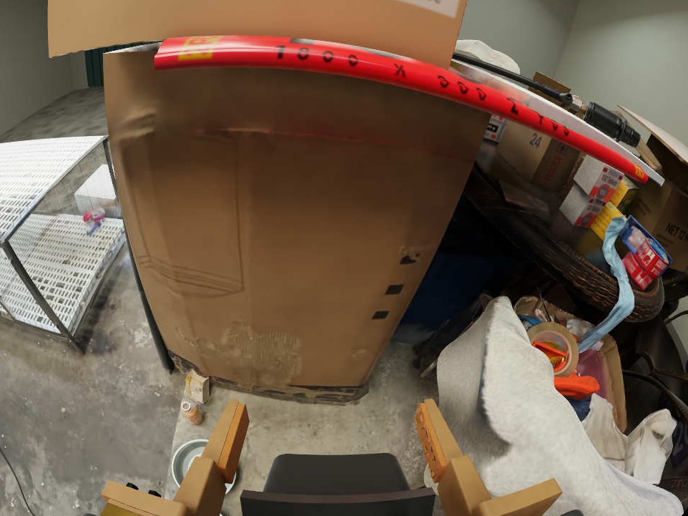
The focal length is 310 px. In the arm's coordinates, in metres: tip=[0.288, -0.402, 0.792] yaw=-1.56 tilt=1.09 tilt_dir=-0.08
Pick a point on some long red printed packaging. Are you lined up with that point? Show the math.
Long red printed packaging: pixel (182, 56)
Spot straight below the gripper: (279, 484)
Gap right in the image ≈ -0.117 m
Gap up in the image ≈ 0.172 m
Image right, in the arm's axes = (cos(yaw), sin(yaw)) = (cos(-1.56), sin(-1.56)) = (0.011, -1.000)
Image up, in the arm's axes = (-sin(yaw), cos(yaw)) = (1.000, 0.011)
Move = gap right × image right + gap up × image up = -0.117 × (0.011, -1.000) + 0.172 × (1.000, 0.011) = (0.171, 0.119) m
Goal = tip + move = (0.288, -0.402) + (0.171, 0.119) = (0.459, -0.283) m
Distance to move = √(0.171² + 0.119²) = 0.208 m
Lined up (within 0.02 m)? 0.208 ≥ 0.02, so no
